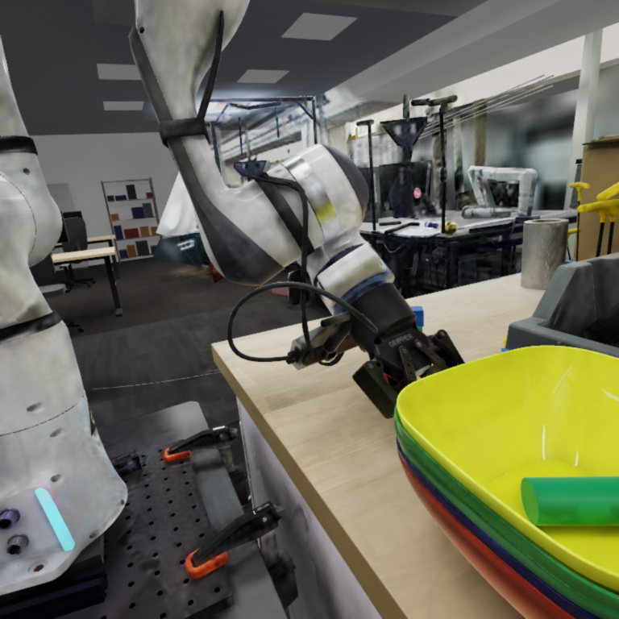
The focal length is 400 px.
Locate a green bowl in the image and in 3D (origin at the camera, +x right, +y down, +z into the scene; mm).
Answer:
(446, 476), at (78, 95, 229)

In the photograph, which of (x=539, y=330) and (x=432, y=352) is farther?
(x=432, y=352)

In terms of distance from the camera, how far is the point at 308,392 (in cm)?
57.7

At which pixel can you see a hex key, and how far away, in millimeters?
(614, 203), 901 millimeters

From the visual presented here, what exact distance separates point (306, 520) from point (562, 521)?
36.9 cm

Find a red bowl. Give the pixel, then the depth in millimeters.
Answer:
(517,596), 205 millimeters

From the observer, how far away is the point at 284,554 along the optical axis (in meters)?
0.48

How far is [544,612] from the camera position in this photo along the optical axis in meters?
0.19

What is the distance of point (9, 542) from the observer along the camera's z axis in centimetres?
38.8

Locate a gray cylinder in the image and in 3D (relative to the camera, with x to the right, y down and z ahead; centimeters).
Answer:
[544,234], at (53.9, -17.3, 92.7)

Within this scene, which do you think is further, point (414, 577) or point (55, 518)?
point (55, 518)

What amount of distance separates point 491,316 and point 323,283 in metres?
0.54

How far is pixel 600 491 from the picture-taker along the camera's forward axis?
26.1 cm

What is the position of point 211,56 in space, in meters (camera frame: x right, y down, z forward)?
(-0.091, -0.236, 0.377)

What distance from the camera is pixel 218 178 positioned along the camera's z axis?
39.2cm

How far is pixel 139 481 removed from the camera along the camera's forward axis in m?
0.56

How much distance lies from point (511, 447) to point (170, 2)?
1.517 feet

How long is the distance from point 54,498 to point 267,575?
8.93 inches

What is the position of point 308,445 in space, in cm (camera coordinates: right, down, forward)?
(-0.1, 15.3, 45.5)

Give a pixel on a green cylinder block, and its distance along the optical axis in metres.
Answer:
[583,496], 0.260 metres

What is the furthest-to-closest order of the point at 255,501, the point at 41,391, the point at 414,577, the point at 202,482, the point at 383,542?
the point at 255,501 → the point at 202,482 → the point at 41,391 → the point at 383,542 → the point at 414,577

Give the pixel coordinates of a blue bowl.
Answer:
[570, 607]

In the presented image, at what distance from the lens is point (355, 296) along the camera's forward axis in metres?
0.46
